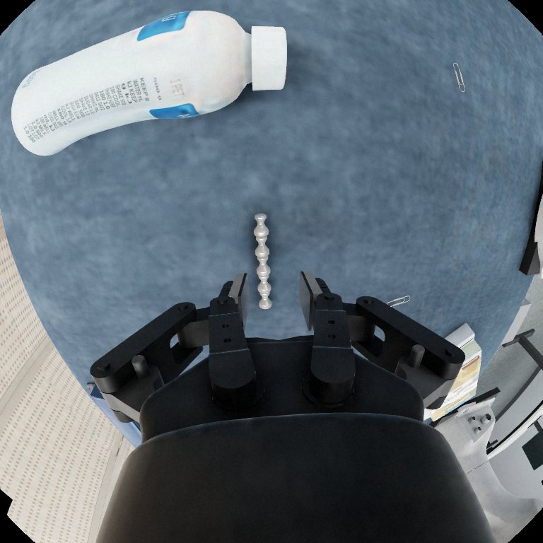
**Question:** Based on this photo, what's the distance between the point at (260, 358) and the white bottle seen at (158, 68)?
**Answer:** 12.9 centimeters

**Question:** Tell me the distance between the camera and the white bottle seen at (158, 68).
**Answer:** 7.7 centimeters

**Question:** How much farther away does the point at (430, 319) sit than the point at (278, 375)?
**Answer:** 17.2 centimeters

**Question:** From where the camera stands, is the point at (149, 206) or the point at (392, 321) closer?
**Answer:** the point at (392, 321)

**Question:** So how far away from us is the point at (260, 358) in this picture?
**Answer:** 7.7 centimeters

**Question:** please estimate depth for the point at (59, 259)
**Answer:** 18.6 centimeters

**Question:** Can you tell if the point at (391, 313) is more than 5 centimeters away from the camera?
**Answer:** yep

